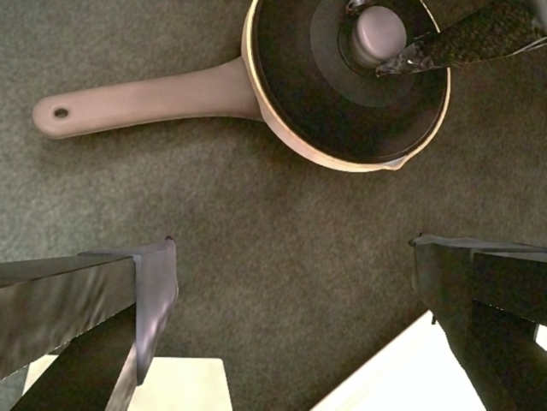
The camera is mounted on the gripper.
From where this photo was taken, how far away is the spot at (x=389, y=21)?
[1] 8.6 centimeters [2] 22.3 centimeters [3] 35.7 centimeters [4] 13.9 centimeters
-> 2
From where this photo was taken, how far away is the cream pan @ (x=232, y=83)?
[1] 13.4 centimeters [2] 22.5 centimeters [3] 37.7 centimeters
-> 2
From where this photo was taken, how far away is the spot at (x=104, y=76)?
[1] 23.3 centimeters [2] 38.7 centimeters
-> 1
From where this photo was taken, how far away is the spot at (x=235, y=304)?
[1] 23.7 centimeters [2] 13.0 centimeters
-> 1
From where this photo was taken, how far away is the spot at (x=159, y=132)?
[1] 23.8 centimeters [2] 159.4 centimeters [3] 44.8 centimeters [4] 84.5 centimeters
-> 1
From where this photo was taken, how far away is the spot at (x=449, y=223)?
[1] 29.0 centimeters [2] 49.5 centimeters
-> 1
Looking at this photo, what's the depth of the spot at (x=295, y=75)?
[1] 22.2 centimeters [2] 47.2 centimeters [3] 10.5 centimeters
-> 1
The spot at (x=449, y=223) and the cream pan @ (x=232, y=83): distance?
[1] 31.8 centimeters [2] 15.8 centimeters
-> 2
